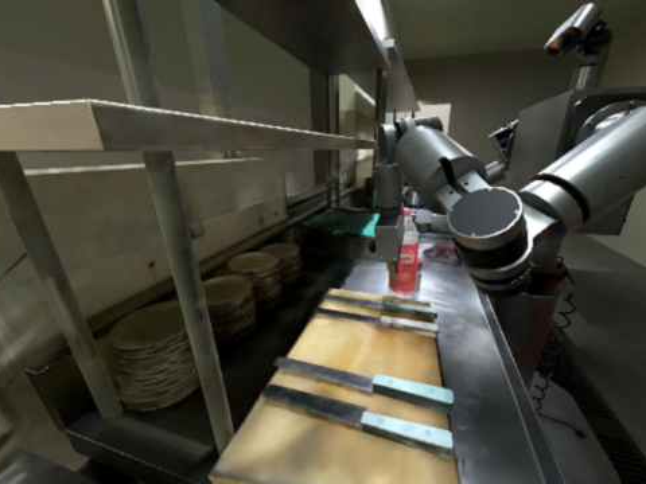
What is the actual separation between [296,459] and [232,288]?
16.13 inches

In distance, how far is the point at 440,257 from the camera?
3.206 ft

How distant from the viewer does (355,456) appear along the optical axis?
1.097ft

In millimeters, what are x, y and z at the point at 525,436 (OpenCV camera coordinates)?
(329, 314, 375)

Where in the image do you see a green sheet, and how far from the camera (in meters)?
(334, 221), 1.169 meters

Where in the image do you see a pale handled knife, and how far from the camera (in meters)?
[405,311], 0.606 meters

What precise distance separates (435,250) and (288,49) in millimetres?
929

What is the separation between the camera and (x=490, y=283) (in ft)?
0.98

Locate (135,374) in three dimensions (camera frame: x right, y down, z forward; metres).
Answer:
(-0.310, 0.226, 0.474)

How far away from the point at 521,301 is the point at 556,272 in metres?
0.12

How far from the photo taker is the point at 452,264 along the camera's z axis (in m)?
0.95

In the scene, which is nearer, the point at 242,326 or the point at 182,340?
the point at 182,340

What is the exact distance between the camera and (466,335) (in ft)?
1.96

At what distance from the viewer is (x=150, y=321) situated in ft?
1.71

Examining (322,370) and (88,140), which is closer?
(88,140)

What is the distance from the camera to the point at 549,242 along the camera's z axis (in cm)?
64.4

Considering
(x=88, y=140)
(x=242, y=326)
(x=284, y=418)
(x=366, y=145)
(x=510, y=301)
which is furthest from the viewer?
(x=366, y=145)

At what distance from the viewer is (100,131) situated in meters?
0.19

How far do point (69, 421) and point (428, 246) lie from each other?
1.18 m

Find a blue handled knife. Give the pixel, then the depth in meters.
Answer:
[389, 429], 0.344 meters

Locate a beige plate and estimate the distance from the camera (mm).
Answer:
(170, 315), 537 mm
